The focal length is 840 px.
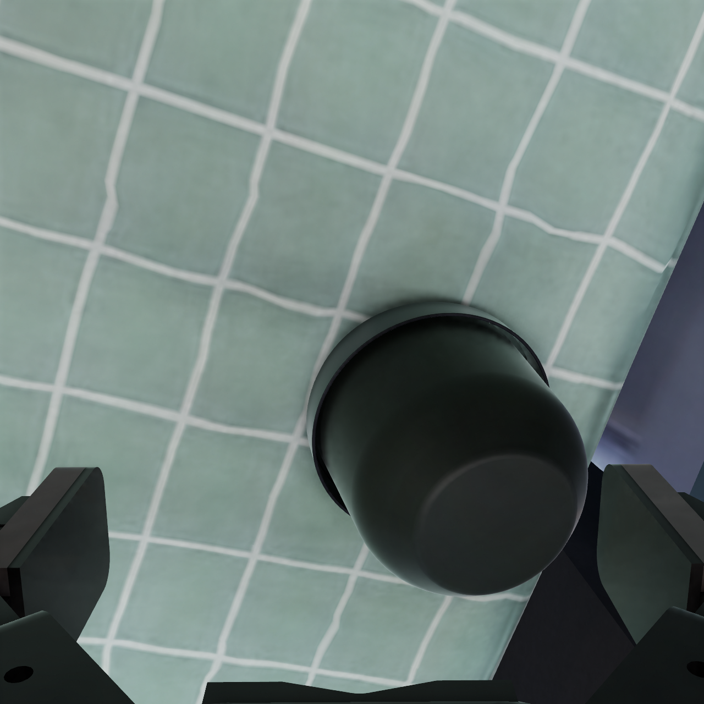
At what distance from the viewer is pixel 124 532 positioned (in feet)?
0.93

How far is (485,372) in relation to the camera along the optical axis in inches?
9.29

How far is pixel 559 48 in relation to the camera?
25.2 centimetres

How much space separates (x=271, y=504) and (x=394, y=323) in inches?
3.17

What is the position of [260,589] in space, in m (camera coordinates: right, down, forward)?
(-0.033, 0.087, 0.308)

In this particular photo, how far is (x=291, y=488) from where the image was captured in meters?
0.29

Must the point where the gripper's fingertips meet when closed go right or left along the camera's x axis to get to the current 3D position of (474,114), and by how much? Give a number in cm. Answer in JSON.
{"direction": "right", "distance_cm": 3.7}

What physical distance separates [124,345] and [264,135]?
0.253 feet

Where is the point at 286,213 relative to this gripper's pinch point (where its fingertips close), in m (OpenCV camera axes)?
(-0.020, -0.069, 0.104)

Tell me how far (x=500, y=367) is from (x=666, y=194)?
91 mm

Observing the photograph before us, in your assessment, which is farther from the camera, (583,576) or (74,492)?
(583,576)

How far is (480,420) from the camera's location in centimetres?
22.4

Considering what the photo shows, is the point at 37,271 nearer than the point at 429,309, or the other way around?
the point at 37,271

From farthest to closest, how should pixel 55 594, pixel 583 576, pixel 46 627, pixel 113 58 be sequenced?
1. pixel 583 576
2. pixel 113 58
3. pixel 55 594
4. pixel 46 627

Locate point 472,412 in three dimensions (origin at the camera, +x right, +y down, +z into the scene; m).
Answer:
(0.032, 0.016, 0.225)

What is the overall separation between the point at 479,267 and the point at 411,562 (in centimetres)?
9.8

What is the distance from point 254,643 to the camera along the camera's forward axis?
0.32 meters

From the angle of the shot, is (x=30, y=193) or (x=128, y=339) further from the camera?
(x=128, y=339)

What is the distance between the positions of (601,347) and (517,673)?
33.3 centimetres

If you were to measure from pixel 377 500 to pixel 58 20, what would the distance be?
15.3cm

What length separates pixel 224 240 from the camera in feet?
0.84

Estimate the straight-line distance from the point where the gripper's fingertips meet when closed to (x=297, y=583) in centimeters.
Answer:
16.9

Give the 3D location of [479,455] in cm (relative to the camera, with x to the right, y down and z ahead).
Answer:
(3.3, 2.7, 22.0)

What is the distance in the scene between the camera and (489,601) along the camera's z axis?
32.9cm

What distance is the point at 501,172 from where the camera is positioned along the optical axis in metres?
0.26

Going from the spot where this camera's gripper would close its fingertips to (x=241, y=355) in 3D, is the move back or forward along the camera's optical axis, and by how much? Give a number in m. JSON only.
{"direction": "forward", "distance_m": 0.118}

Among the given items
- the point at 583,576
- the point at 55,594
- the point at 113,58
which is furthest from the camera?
the point at 583,576
